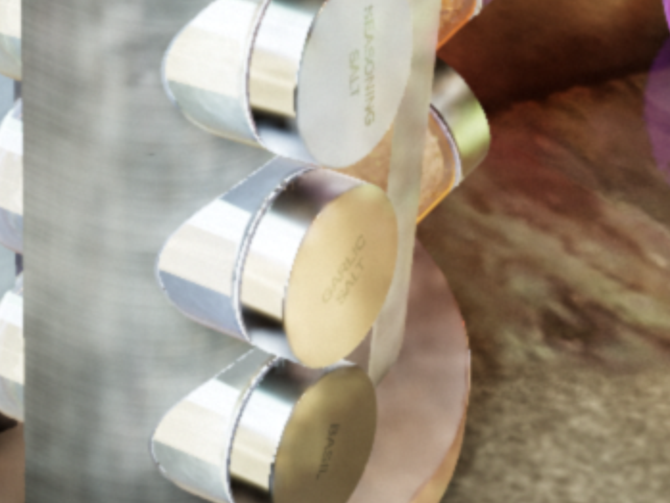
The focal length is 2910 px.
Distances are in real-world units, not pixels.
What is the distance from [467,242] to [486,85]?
2.94 inches

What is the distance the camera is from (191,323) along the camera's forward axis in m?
0.67

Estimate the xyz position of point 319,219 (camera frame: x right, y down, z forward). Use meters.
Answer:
(-0.003, -0.007, 0.636)

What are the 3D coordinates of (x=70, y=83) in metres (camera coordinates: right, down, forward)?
(-0.057, -0.036, 0.623)

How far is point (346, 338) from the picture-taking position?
0.66 m

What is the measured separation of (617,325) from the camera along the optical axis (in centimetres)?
83.1

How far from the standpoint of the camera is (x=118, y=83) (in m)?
0.62

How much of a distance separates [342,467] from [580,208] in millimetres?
195

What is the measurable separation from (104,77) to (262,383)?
0.10m

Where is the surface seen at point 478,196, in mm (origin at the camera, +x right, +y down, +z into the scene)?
(43, -16, 870)

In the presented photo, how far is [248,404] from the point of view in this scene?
678mm

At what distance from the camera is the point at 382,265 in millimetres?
664

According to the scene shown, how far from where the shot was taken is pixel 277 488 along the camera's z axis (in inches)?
26.64

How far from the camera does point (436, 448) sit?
2.474ft

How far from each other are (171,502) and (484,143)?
141 mm

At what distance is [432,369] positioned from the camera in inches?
30.58
